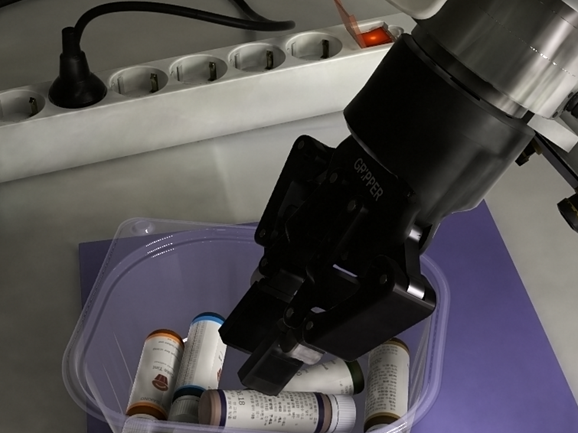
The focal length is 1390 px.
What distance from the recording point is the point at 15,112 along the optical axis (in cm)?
94.9

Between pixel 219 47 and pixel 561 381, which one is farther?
pixel 219 47

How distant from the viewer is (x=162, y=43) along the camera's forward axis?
1.069 m

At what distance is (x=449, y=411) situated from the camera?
29.09 inches

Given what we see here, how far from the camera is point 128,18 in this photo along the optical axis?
1103 millimetres

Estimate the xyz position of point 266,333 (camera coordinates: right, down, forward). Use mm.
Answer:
(-11, 58, 684)

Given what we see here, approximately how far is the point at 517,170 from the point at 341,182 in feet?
1.008

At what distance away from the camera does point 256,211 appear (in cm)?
89.3

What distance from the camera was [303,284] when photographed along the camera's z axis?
637 millimetres

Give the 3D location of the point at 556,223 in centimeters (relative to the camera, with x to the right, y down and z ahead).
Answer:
(16.9, 0.4, 87.4)

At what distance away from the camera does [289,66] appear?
95.3cm

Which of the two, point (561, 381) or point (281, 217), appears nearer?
point (281, 217)

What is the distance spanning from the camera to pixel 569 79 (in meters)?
0.590

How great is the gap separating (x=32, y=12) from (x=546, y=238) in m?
0.479

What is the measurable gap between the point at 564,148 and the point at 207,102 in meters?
0.360

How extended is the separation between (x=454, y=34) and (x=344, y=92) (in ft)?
1.308

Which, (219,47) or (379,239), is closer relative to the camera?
(379,239)

